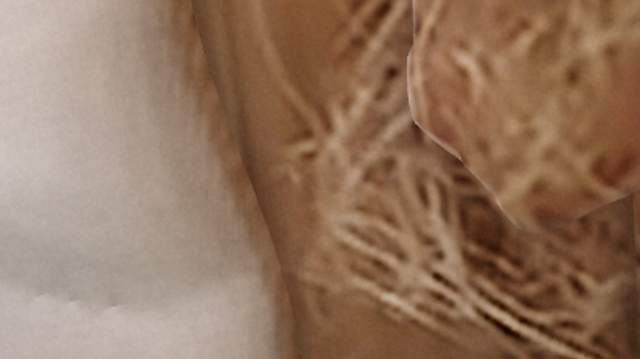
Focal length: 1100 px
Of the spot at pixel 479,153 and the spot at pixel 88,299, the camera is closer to the spot at pixel 479,153.
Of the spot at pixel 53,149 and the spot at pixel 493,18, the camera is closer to the spot at pixel 493,18.
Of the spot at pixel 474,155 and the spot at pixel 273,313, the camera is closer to the spot at pixel 474,155.
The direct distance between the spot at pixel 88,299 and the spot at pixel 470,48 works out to 78 mm.
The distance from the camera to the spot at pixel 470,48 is 139 mm.
